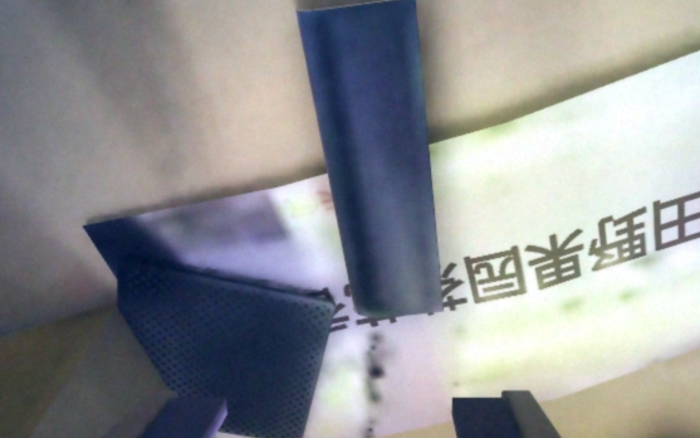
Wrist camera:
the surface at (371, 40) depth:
10.2 cm
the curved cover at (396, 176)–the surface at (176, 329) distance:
7.2 cm
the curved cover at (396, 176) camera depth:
11.4 cm
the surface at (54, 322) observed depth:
14.6 cm
